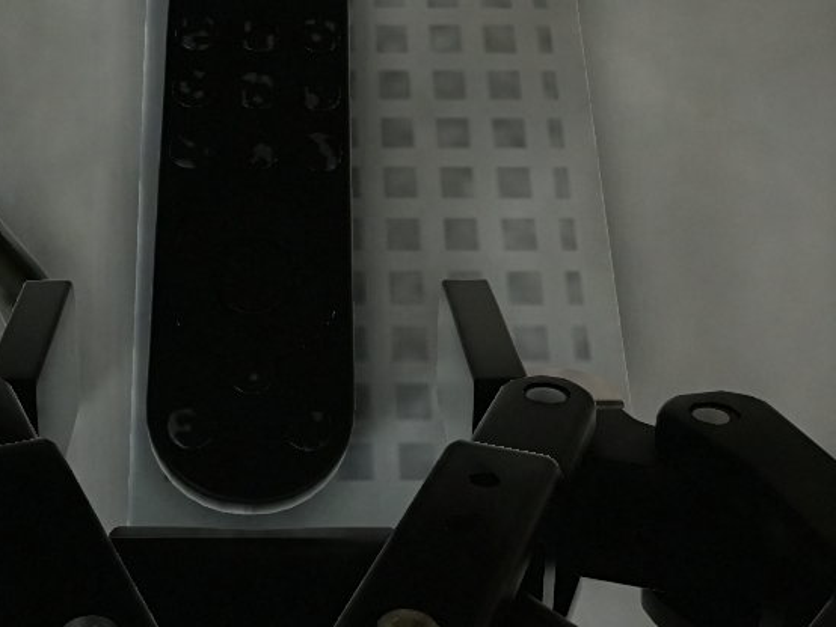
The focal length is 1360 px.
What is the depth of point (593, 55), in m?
0.288
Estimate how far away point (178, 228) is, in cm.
22.8
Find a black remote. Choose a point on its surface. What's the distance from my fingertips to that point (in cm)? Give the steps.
Where the fingertips would meet: at (256, 332), depth ≈ 21.2 cm
Black remote: at (239, 146), depth ≈ 23.4 cm
Ahead = object depth − fingertip depth = 23.4 − 21.2 = 2.2 cm
Right of the fingertips ≈ -0.3 cm
Down from the fingertips ≈ -3.0 cm
Total distance = √(ahead² + right² + down²) = √(2.2² + (-0.3)² + (-3.0)²) = 3.7 cm
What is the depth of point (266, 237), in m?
0.227
